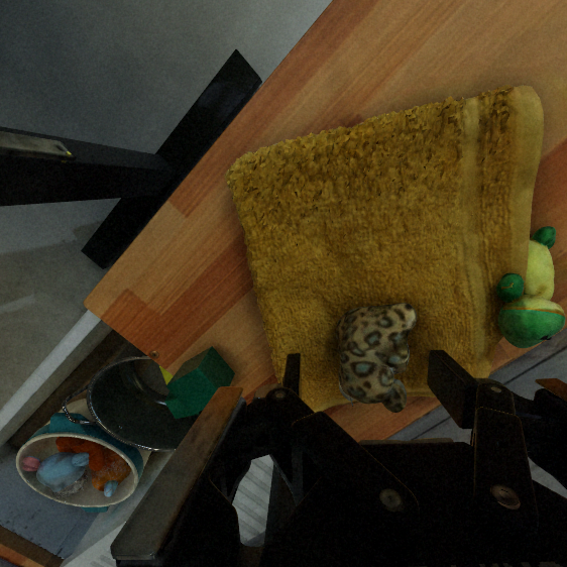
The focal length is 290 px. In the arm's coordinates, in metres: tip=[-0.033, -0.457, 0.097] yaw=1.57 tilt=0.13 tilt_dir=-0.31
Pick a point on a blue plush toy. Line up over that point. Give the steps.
Blue plush toy: at (50, 474)
Spot straight below the gripper: (357, 337)
Error right in the picture ≈ -0.318 m
Error up in the picture ≈ -0.193 m
Picture right, in the arm's axes = (cos(yaw), sin(yaw)) = (cos(1.57), sin(1.57)) = (0.001, 1.000)
Picture up, in the arm's axes = (-sin(yaw), cos(yaw)) = (-1.000, 0.001)
Move = error right * picture right + error up * picture up = -0.318 * (0.001, 1.000) + (-0.193) * (-1.000, 0.001) = (0.193, -0.318) m
New position = tip + move = (-0.033, -0.457) + (0.193, -0.318) = (0.160, -0.775) m
Distance to move = sqrt(0.193^2 + (-0.318)^2) = 0.372 m
Lined up to begin with (within 0.02 m)? 0.372 >= 0.02, so no
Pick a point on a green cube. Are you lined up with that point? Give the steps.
Green cube: at (198, 388)
Spot straight below the gripper: (357, 337)
Error right in the picture ≈ -0.109 m
Error up in the picture ≈ -0.035 m
Picture right, in the arm's axes = (cos(yaw), sin(yaw)) = (cos(1.57), sin(1.57)) = (0.001, 1.000)
Picture up, in the arm's axes = (-sin(yaw), cos(yaw)) = (-1.000, 0.001)
Move = error right * picture right + error up * picture up = -0.109 * (0.001, 1.000) + (-0.035) * (-1.000, 0.001) = (0.035, -0.109) m
New position = tip + move = (-0.033, -0.457) + (0.035, -0.109) = (0.002, -0.566) m
Distance to move = sqrt(0.035^2 + (-0.109)^2) = 0.114 m
Lined up (within 0.02 m)? 0.114 >= 0.02, so no
